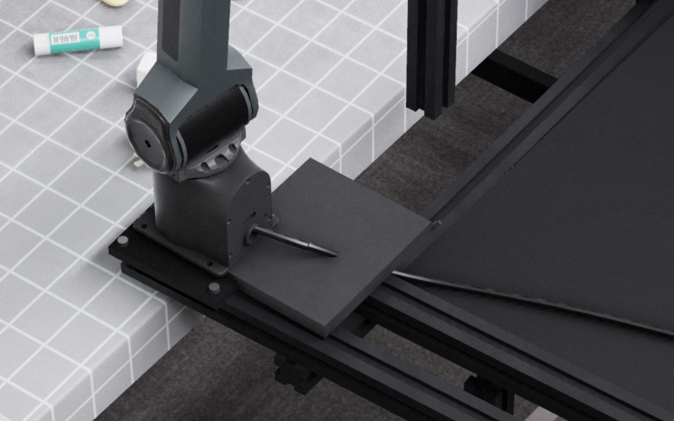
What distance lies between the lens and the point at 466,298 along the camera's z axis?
2405 millimetres

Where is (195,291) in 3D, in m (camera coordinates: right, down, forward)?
(-0.115, 0.066, 2.370)

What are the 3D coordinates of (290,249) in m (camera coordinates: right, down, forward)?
(-0.038, 0.032, 2.394)

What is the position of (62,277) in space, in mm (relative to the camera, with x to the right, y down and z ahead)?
(-233, 57, 2466)

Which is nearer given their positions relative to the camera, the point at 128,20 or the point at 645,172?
the point at 645,172

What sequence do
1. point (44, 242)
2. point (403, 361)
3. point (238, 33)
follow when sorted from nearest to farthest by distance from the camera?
point (403, 361)
point (44, 242)
point (238, 33)

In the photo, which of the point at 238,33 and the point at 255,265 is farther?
the point at 238,33

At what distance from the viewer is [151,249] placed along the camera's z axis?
2404 millimetres

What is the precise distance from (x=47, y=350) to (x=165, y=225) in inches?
5.70

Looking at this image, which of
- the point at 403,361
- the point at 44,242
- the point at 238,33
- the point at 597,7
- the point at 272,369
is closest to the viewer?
the point at 403,361

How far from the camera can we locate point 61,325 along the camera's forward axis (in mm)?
2427

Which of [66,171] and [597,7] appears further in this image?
[597,7]

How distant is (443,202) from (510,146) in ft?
0.307

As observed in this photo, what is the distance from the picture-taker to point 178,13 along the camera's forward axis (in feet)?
7.263

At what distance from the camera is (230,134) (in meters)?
2.332

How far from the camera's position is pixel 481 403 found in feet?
7.529

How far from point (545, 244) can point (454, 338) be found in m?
0.150

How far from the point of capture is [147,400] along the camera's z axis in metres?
3.327

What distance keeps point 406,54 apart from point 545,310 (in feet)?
0.908

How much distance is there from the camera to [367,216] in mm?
2419

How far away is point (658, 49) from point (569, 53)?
1118 mm

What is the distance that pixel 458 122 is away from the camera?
3638 millimetres

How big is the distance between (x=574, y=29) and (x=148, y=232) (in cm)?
145.0
